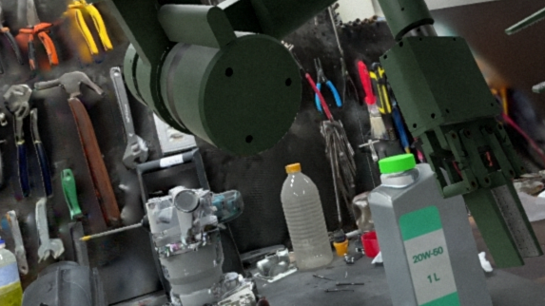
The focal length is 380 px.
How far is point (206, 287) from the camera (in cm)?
36.6
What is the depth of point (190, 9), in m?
0.192
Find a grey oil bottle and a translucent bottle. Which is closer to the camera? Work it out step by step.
Grey oil bottle: at (425, 252), depth: about 44.7 cm
Translucent bottle: at (307, 239), depth: about 75.6 cm
Compare the depths: 44.7 < 75.6
Answer: grey oil bottle
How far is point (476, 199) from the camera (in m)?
0.348
